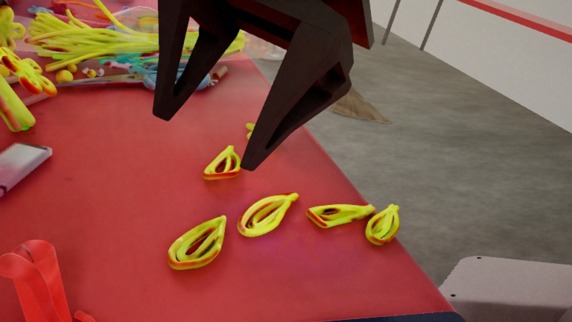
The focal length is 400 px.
**Question:** Which of the spot at pixel (48, 10) or the blue handled scissors at pixel (141, 77) is the shorter distance from the camera?
**Answer:** the blue handled scissors at pixel (141, 77)

**Question:** Tell me how far into the scene the white pink rectangular block at pixel (16, 161) sits, measured from the camera.
**Answer:** 34.3 cm

**Question:** Measure how far the large yellow flower at pixel (22, 66) and the blue handled scissors at pixel (141, 77) are from each other.
**Answer:** 22.7 cm

**Question:** Tell me if the large yellow flower at pixel (22, 66) is beyond 74 cm from the camera.
**Answer:** no

**Question:** nearer the camera? the spot at pixel (333, 23) or the spot at pixel (349, 20)
**Answer:** the spot at pixel (333, 23)

**Question:** Which is more close to camera, the spot at pixel (293, 26) or the spot at pixel (518, 299)?
**Answer:** the spot at pixel (293, 26)

**Question:** What distance is the spot at pixel (324, 16) from the camera at?
**Answer:** 18.5 cm

**Question:** How much distance lies between the spot at pixel (356, 33) and the white pink rectangular block at pixel (16, 161), point to point?
**Answer:** 30.1 cm

